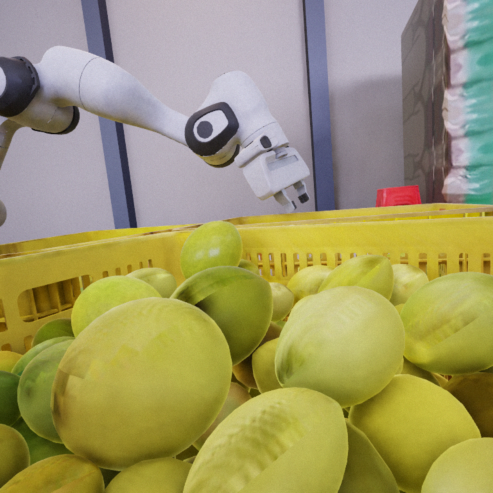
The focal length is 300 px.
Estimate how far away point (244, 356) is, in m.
0.17
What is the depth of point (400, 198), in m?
2.04
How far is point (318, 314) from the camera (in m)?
0.13
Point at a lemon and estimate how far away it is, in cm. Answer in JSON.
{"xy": [348, 361], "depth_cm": 11.6}
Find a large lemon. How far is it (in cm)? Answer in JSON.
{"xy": [165, 386], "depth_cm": 10.1}
